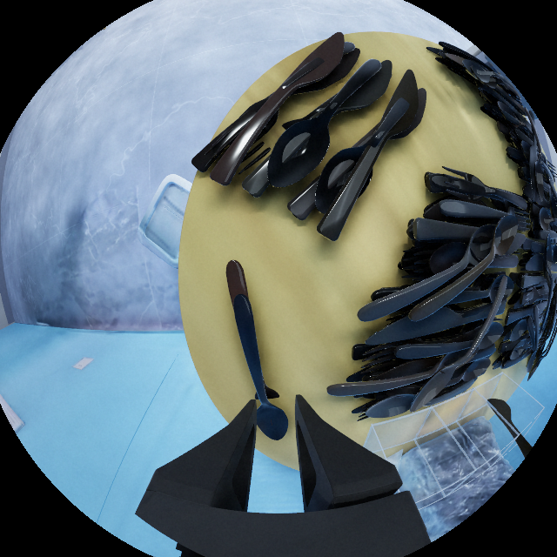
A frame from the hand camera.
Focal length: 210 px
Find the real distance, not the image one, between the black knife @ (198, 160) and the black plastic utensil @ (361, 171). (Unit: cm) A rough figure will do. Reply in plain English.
Estimated: 10 cm.

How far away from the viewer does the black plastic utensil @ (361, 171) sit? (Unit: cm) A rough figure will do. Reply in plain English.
10 cm from the camera.

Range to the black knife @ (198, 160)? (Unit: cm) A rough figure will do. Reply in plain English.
The camera is 11 cm from the black knife @ (198, 160).

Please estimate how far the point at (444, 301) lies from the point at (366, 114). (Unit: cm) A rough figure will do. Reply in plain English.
The distance is about 13 cm.

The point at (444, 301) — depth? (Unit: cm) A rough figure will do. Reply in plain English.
Close to 10 cm.

